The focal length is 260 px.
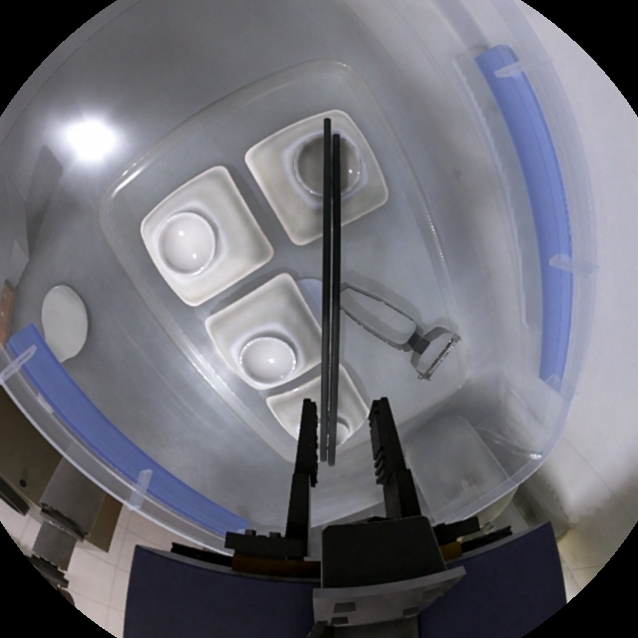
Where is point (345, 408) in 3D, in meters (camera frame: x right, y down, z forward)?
(0.023, 0.078, 0.217)

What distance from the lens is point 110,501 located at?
921 millimetres

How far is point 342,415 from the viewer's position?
21.4 centimetres

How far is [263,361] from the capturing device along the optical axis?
178 mm

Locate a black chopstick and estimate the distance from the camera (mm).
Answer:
(325,393), 185 mm

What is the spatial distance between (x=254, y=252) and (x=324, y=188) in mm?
64

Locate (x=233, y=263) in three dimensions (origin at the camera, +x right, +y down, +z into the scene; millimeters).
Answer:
(-55, -36, 159)

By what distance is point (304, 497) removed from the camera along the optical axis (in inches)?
2.96

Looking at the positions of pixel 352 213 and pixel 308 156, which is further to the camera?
pixel 352 213

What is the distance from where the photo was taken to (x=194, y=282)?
154 millimetres

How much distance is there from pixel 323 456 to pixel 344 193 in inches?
8.33

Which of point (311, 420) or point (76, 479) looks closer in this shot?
point (311, 420)

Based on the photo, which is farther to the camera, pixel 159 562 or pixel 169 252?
pixel 169 252

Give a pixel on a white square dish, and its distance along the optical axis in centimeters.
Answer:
(212, 242), 13.9 centimeters

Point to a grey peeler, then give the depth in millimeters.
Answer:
[416, 345], 222 millimeters

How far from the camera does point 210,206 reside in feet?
0.45

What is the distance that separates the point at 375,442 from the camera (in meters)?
0.10

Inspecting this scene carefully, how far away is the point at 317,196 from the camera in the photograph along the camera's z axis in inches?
5.52

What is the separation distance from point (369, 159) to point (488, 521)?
1.192 feet
